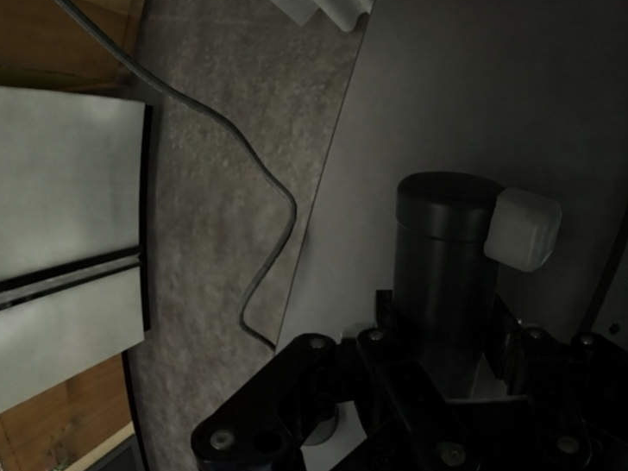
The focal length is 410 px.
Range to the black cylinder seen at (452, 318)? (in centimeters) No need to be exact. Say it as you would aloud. thirteen centimetres
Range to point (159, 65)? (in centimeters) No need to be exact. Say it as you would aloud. one hundred thirty centimetres
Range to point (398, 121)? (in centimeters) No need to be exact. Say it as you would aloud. twenty centimetres
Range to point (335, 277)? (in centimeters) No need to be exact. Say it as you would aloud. twenty-three centimetres
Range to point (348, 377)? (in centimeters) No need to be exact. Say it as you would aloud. twelve centimetres
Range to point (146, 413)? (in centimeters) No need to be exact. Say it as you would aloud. one hundred sixty-six centimetres
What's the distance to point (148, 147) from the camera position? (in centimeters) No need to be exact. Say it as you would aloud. one hundred thirty-five centimetres
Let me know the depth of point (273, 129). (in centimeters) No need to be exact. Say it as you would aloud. one hundred seventeen centimetres
